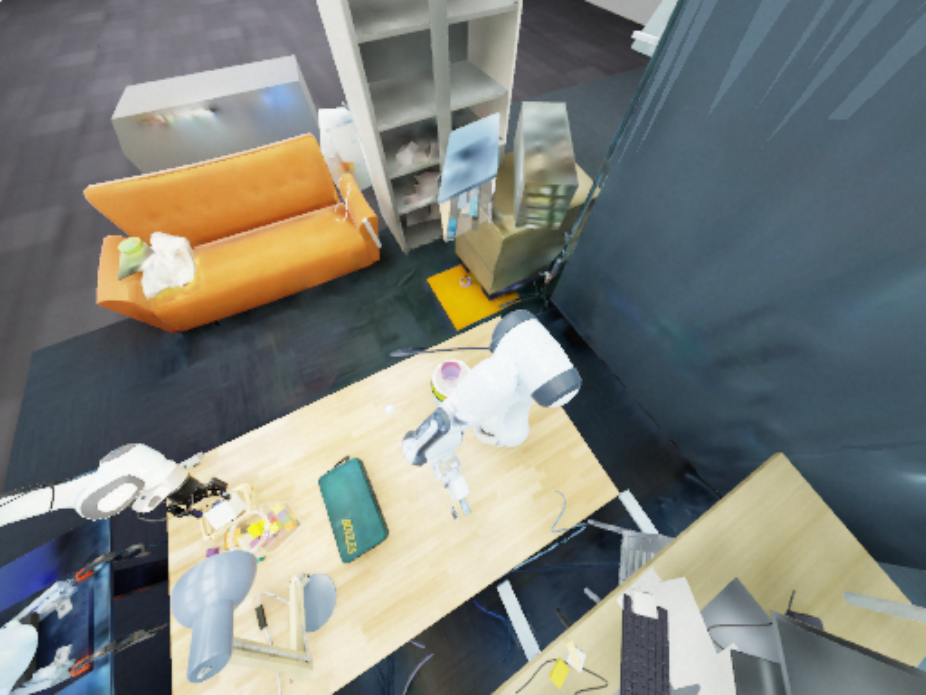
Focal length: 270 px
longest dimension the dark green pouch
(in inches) 12.3
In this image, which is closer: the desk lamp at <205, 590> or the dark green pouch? desk lamp
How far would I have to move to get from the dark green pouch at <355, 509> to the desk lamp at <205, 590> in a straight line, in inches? 17.5
